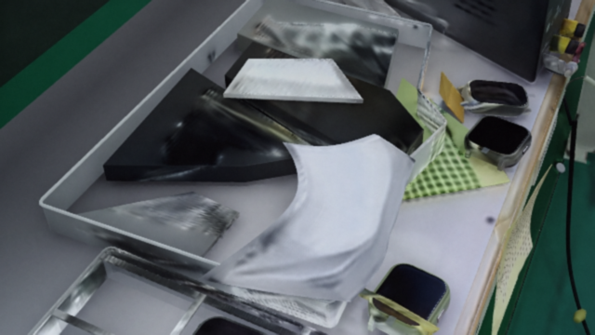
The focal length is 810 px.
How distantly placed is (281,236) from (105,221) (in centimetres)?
14.0

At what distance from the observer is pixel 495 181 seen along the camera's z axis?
1.977ft

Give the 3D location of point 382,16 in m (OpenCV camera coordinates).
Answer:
(0.078, -0.139, 0.744)

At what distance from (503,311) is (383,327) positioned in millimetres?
188

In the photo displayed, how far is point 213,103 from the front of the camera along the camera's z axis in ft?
2.158

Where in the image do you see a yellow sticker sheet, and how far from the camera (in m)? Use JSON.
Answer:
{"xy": [522, 246], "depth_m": 0.672}

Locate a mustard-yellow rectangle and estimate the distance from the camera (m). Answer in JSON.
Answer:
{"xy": [451, 100], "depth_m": 0.671}

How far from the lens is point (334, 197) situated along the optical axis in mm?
536

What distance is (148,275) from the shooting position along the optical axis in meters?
0.513

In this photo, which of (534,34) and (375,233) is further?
(534,34)

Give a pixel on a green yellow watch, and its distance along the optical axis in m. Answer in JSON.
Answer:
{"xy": [397, 295], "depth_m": 0.506}

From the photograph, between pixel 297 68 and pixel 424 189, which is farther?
pixel 297 68

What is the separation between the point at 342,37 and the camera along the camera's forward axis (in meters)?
0.722

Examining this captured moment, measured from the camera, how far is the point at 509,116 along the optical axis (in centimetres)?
66.2

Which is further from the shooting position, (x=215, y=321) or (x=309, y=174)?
(x=309, y=174)

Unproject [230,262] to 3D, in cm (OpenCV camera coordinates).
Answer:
(-4.3, 6.0, 51.0)

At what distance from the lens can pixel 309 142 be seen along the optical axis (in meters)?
0.622

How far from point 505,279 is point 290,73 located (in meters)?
0.236

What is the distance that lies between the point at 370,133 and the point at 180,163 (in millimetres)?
143

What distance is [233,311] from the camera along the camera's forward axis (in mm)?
490
